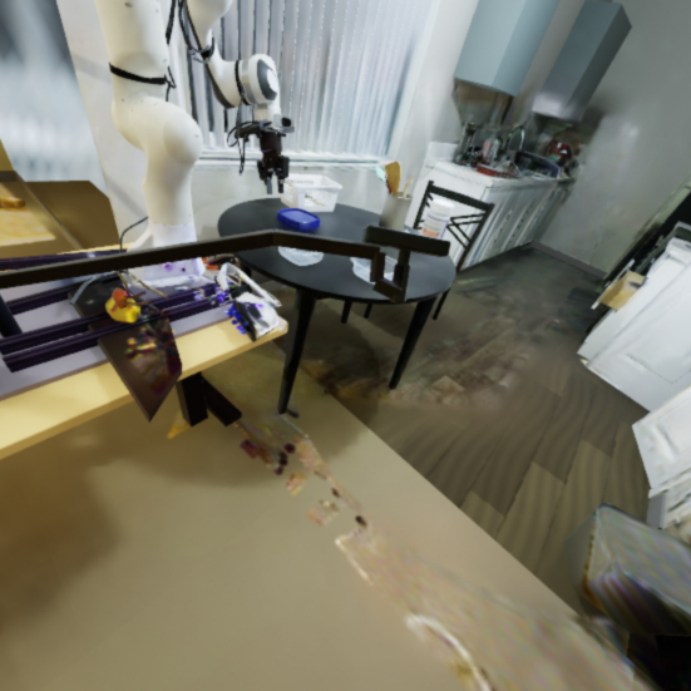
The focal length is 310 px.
(1) Need depth of the white plastic basket at x=297, y=189 from the camera. Report lengths in cm. Leave out the unit.
Solution: 158.0
(2) Need depth of the surface at x=342, y=299 from the camera. Report lengths in cm. Leave out the unit.
Solution: 108.7
(3) Need depth of the surface at x=138, y=89 from the camera. Report lengths in cm. Leave out the unit.
Solution: 72.3
(4) Need depth of the surface at x=381, y=235 from the camera. Report lengths in cm. Leave out the unit.
Solution: 62.7
(5) Need depth of the surface at x=438, y=272 from the camera. Report lengths in cm. Leave out the unit.
Solution: 140.8
